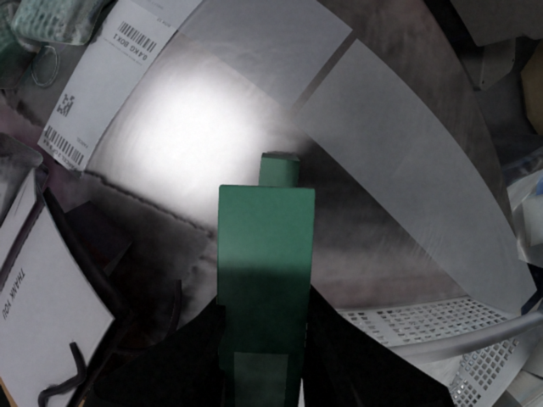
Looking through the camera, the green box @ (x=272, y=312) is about 9 cm away.
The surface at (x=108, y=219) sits 24 cm from the camera.
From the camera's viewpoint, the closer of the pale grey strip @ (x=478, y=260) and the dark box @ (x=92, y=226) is the dark box.
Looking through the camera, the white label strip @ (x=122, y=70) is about 21 cm away.
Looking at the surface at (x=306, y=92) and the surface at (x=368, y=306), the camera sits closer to the surface at (x=306, y=92).
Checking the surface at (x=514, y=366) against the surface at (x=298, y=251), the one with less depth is the surface at (x=298, y=251).
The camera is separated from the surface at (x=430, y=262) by 27 cm.
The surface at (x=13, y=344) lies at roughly 13 cm from the camera.
